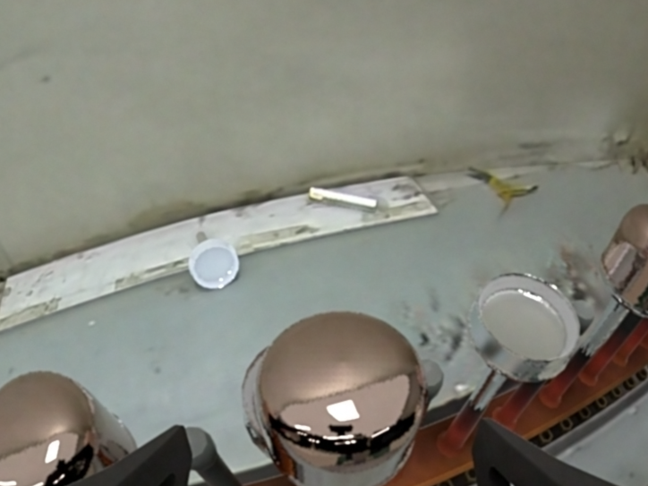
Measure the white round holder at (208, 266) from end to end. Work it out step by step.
Actual span ≈ 5.4 cm
Opposite edges: (206, 287), (220, 240)
Apparent span = √((220 - 206)² + (287 - 240)²) = 49 px
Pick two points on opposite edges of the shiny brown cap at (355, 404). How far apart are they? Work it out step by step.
Actual span ≈ 4.8 cm
Opposite edges: (255, 404), (426, 404)
Apparent span = 426 - 255 = 171 px
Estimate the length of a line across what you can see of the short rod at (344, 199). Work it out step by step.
Actual span ≈ 9.1 cm
Opposite edges: (309, 193), (377, 205)
Apparent span = √((377 - 309)² + (205 - 193)²) = 69 px
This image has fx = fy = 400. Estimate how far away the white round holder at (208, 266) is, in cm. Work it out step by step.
Depth = focal length × actual span / apparent span = 400 × 5.4 / 49 = 44.1 cm
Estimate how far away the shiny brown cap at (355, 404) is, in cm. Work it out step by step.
Depth = focal length × actual span / apparent span = 400 × 4.8 / 171 = 11.2 cm
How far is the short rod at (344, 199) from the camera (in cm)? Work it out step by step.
Depth = focal length × actual span / apparent span = 400 × 9.1 / 69 = 52.8 cm
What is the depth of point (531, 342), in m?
0.165
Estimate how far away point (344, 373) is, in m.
0.107
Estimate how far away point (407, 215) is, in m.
0.508
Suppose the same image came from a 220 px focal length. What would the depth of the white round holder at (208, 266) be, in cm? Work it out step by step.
Depth = focal length × actual span / apparent span = 220 × 5.4 / 49 = 24.2 cm
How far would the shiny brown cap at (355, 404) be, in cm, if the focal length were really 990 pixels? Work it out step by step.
Depth = focal length × actual span / apparent span = 990 × 4.8 / 171 = 27.8 cm
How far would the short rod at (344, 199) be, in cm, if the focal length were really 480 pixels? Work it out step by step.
Depth = focal length × actual span / apparent span = 480 × 9.1 / 69 = 63.3 cm
